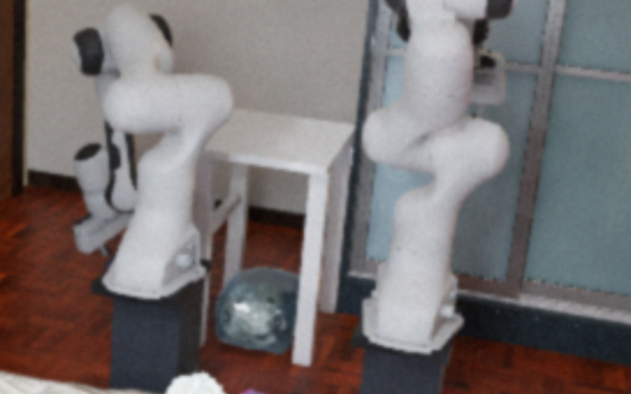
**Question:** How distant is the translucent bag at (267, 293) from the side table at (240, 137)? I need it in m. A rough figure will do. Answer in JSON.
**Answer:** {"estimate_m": 0.4}

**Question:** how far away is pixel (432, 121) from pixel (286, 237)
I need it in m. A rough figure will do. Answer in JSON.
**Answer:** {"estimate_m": 1.8}

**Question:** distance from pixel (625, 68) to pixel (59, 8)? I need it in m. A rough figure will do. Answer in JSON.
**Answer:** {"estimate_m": 1.9}

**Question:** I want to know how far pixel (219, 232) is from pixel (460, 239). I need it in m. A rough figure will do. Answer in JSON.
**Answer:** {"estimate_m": 0.9}

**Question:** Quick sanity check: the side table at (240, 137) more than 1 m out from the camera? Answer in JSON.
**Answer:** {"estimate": true}

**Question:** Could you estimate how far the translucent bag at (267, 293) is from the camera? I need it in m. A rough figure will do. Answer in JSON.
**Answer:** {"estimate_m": 2.7}

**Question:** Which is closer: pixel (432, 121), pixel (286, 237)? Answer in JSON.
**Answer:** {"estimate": "pixel (432, 121)"}

